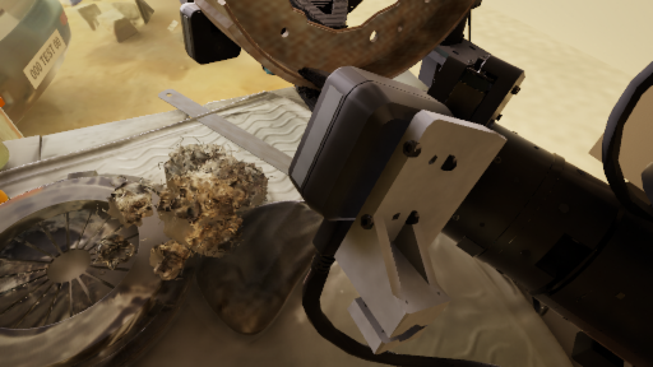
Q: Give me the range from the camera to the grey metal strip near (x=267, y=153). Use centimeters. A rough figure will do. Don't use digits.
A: forty-five centimetres
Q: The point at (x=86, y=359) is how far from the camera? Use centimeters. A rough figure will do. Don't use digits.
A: twenty-eight centimetres
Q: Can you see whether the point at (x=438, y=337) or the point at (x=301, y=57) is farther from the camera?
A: the point at (x=438, y=337)
